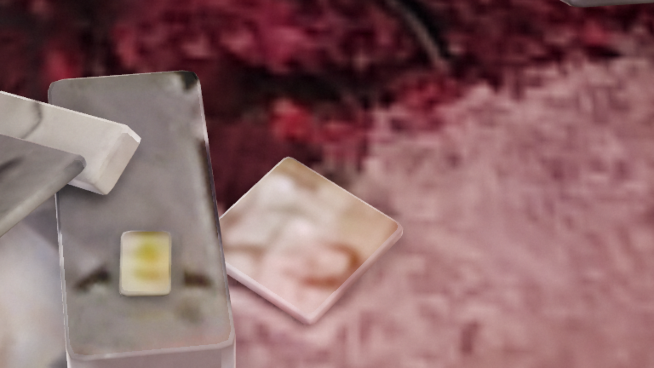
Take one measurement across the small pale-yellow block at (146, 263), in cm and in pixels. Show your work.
Actual span ≈ 2.6 cm
Edges: (120, 263), (171, 263)
Span in the image = 171 − 120 = 51 px
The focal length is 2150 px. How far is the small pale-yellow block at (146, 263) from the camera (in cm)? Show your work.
Distance = focal length × actual span ÷ span in the image = 2150 × 2.6 ÷ 51 = 109.6 cm
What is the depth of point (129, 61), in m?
1.29
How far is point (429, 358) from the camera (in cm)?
115.6
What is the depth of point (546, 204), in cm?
122.8
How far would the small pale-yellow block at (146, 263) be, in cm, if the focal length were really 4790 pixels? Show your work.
Distance = focal length × actual span ÷ span in the image = 4790 × 2.6 ÷ 51 = 244.2 cm
